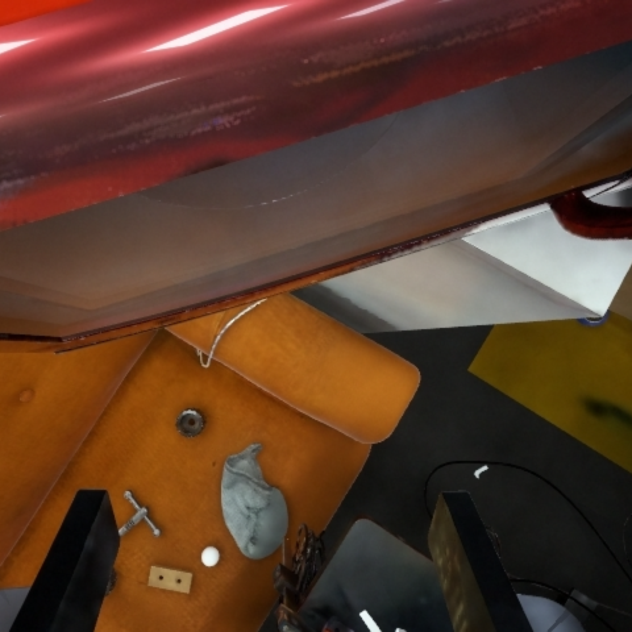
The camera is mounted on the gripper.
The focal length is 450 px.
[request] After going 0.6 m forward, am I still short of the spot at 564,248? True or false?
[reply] false
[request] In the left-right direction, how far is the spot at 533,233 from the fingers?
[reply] 198 mm to the right or so.
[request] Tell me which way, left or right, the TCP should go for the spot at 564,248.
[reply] Pretty sure it's right.
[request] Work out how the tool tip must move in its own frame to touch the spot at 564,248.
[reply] The gripper should go 220 mm to the right, 15 mm down and 231 mm forward.
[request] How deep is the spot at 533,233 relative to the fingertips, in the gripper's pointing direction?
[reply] Still 238 mm.
